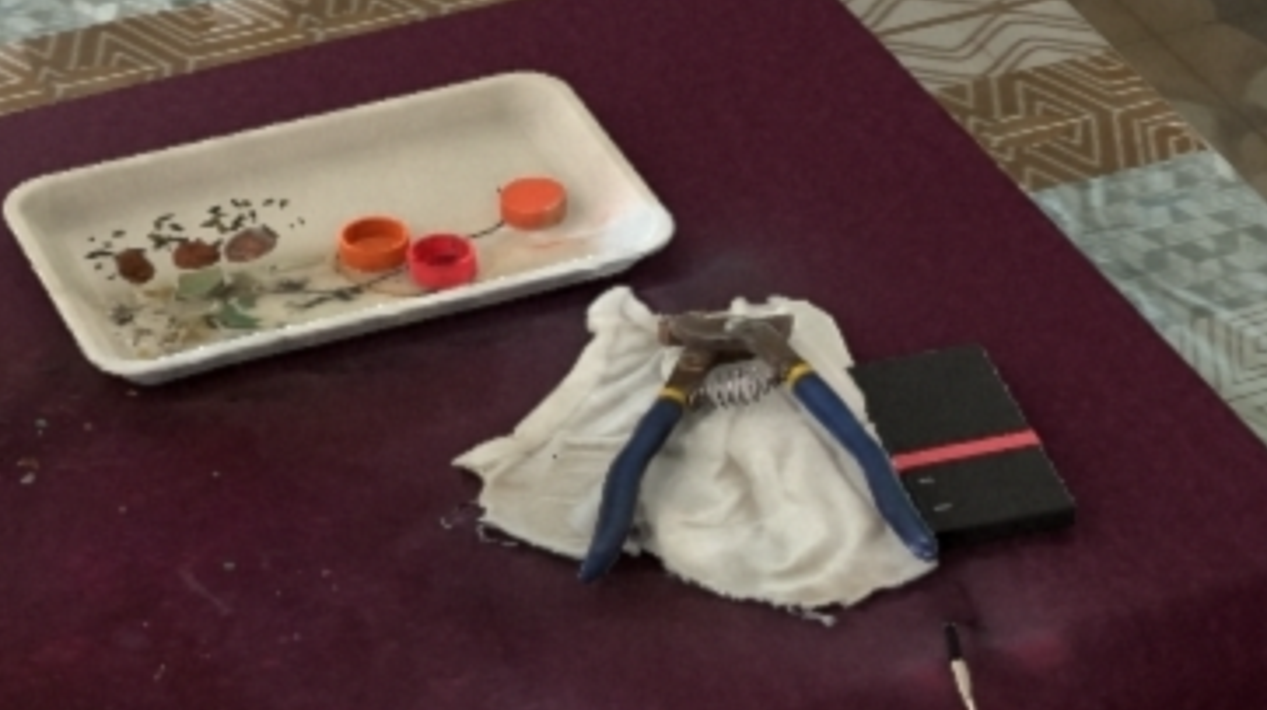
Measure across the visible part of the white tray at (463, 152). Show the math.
Real span ≈ 28.7 cm
Edge pixels: (49, 291), (626, 162)
Span in pixels = √((626 − 49)² + (291 − 162)²) = 591 px
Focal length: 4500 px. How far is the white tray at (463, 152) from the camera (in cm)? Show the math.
Depth = focal length × real span ÷ span in pixels = 4500 × 28.7 ÷ 591 = 218.5 cm
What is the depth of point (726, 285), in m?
2.187
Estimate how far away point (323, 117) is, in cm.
225.8
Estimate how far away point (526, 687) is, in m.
1.921
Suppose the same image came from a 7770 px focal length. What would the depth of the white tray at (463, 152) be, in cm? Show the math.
Depth = focal length × real span ÷ span in pixels = 7770 × 28.7 ÷ 591 = 377.3 cm
